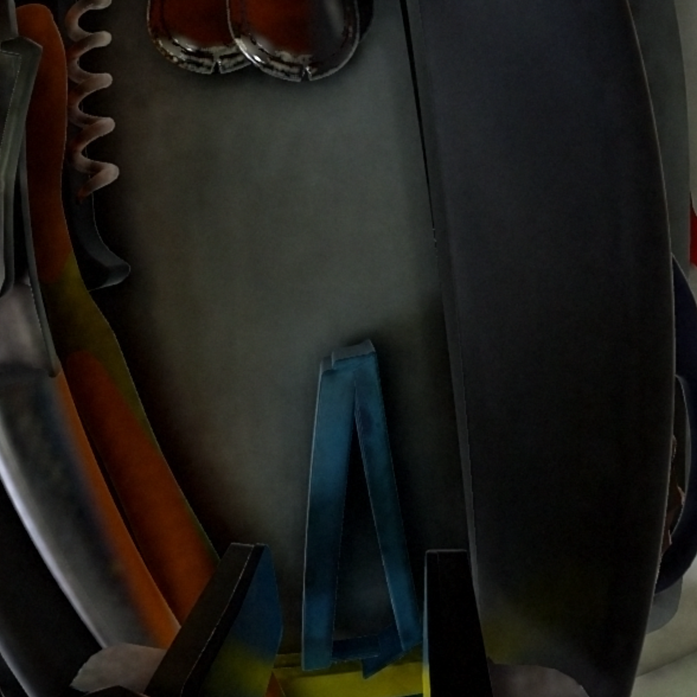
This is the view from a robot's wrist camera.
From the lens, the surface at column 529, row 164 is about 5.6 centimetres away.
From the lens, the blue clip at column 351, row 381 is about 7.9 centimetres away.
From the lens, the surface at column 369, row 416 is about 8.0 centimetres away.
From the lens, the surface at column 153, row 439 is about 8.3 centimetres away.
From the lens, the surface at column 161, row 620 is about 8.4 centimetres away.
From the lens, the surface at column 345, row 168 is about 8.3 centimetres away.
